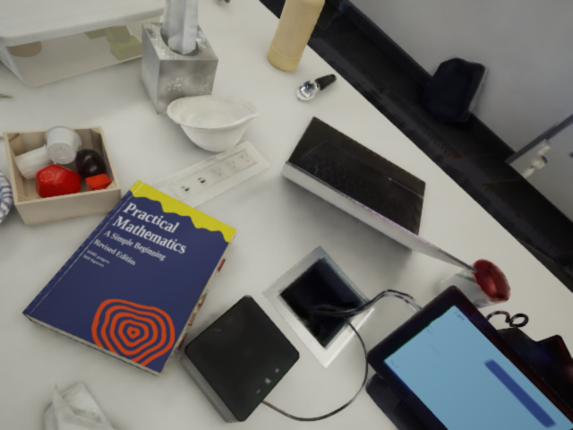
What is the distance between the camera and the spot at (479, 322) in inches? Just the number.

18.5

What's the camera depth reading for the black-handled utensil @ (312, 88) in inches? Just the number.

34.9

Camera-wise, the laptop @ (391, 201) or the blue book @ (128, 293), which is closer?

blue book

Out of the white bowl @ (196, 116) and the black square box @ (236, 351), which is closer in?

black square box

